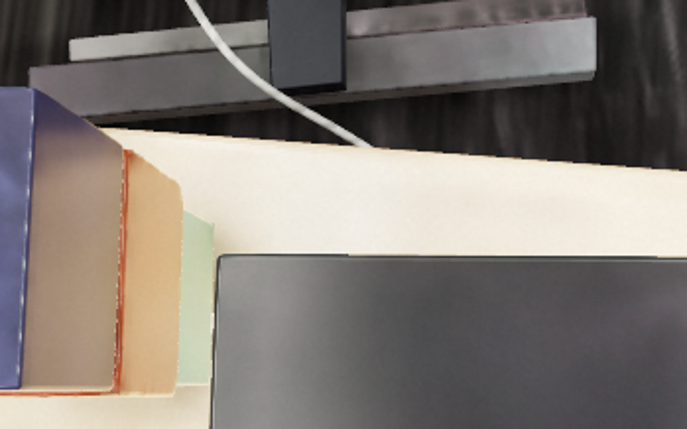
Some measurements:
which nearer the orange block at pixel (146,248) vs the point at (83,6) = The orange block at pixel (146,248)
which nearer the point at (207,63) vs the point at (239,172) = The point at (239,172)
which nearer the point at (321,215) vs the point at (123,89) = The point at (321,215)
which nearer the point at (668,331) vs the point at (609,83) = The point at (668,331)
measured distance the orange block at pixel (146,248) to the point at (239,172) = 84 mm
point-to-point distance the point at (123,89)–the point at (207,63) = 93 mm
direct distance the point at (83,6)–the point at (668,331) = 1364 mm
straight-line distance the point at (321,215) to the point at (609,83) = 1047 mm
